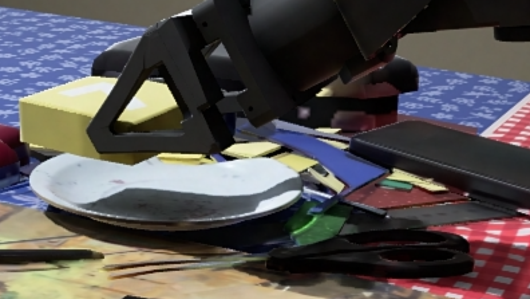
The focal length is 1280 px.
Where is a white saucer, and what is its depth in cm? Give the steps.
Location: (260, 188)
Endpoints: (32, 190), (302, 195)
Apparent size = √((302 - 32)² + (195 - 190)²) = 270 px
True size ≈ 14.8 cm
Depth = focal length × true size / apparent size = 1280 × 14.8 / 270 = 70.2 cm
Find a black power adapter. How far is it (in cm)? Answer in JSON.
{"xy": [522, 168], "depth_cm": 79.2}
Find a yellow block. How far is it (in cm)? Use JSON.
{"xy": [79, 103], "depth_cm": 66.6}
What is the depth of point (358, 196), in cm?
77.3
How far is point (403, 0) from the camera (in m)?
0.581
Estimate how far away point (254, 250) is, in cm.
68.5
